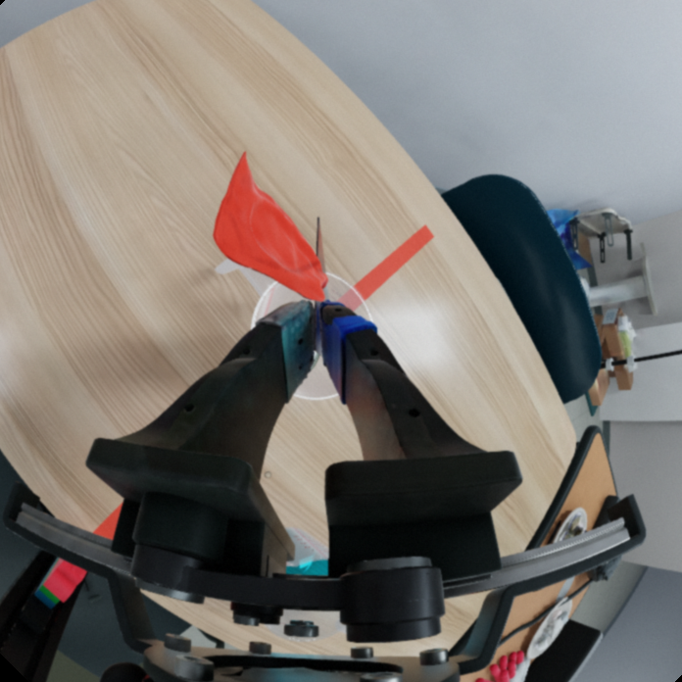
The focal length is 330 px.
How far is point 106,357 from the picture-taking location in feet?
0.788

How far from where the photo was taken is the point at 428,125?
0.922 m

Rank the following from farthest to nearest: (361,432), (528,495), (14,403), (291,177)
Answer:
(528,495), (291,177), (14,403), (361,432)

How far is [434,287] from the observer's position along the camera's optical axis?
39.6 centimetres

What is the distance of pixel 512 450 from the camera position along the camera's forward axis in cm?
43.7

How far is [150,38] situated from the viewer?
0.845 ft

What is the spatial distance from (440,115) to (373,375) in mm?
1128

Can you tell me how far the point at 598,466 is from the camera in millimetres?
572

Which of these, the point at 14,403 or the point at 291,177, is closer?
the point at 14,403

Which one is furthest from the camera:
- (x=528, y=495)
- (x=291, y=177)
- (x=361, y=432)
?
(x=528, y=495)

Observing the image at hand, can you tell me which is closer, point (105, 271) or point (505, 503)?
point (105, 271)

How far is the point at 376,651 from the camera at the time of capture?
311mm

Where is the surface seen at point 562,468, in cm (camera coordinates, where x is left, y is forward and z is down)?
(-42.5, 50.3, 25.2)

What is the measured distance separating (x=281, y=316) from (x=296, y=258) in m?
0.022

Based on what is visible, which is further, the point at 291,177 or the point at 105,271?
the point at 291,177

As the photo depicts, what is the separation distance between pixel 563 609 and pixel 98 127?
1257 mm

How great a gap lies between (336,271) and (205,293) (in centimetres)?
13.7

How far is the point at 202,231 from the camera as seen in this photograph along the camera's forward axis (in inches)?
11.26

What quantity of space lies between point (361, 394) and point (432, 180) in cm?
148.2

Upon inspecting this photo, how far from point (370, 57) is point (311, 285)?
0.895 m

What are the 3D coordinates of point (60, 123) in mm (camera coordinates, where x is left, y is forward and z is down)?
(320, 215, -238)

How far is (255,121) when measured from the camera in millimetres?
316

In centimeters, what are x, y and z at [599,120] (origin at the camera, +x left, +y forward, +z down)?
(-94.0, 74.0, -80.1)
